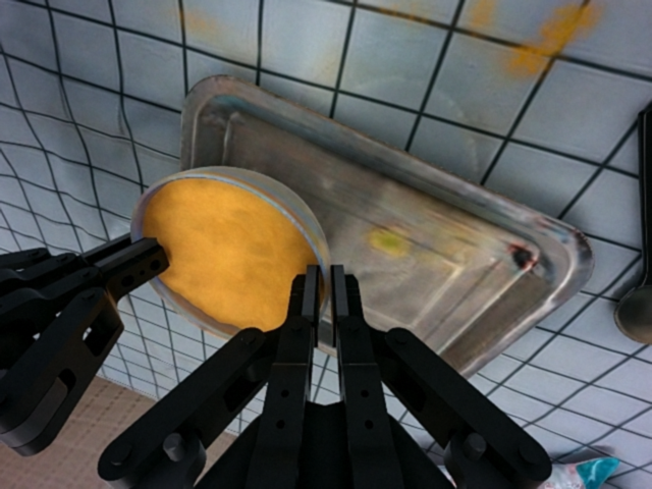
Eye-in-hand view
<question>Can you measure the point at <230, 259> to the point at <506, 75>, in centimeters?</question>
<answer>17.1</answer>
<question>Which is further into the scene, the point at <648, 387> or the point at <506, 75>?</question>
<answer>point at <648, 387></answer>
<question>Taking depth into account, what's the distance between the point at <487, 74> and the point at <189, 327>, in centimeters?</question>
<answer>34.4</answer>
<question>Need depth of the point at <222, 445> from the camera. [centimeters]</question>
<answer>50.8</answer>
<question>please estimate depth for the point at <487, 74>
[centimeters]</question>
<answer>14.5</answer>
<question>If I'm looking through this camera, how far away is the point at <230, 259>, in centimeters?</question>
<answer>17.7</answer>
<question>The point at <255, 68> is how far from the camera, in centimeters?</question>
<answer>17.3</answer>
